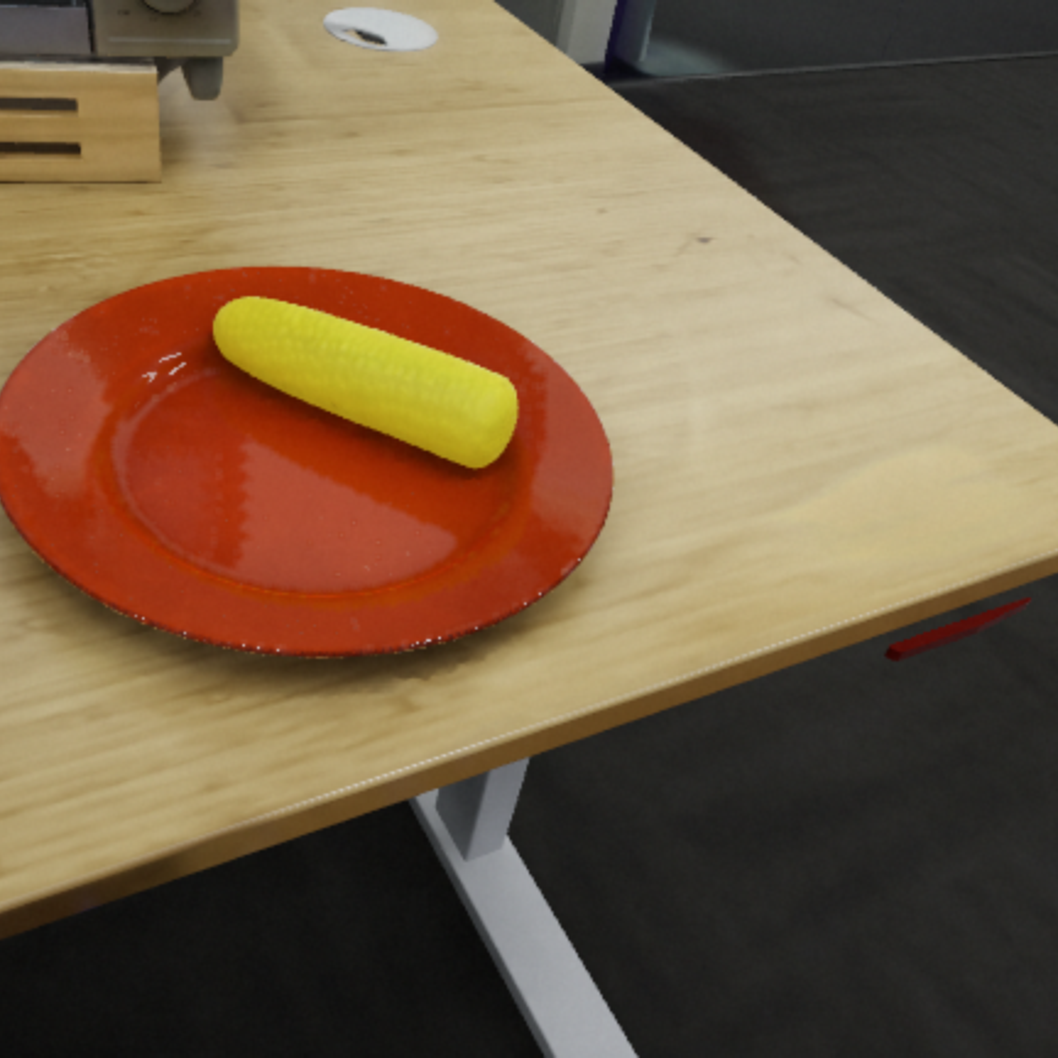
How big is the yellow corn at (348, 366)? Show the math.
Actual span ≈ 14.6 cm
Edge pixels: (217, 314), (511, 431)
Span in pixels = sqrt((511 - 217)^2 + (431 - 314)^2) = 316 px
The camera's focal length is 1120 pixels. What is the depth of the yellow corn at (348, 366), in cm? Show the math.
Distance from the camera = focal length * actual span / span in pixels = 1120 * 14.6 / 316 = 51.7 cm
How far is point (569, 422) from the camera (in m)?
0.508
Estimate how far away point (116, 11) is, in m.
0.601
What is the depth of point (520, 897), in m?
1.231
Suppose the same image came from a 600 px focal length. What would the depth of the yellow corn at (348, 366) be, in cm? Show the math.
Distance from the camera = focal length * actual span / span in pixels = 600 * 14.6 / 316 = 27.7 cm
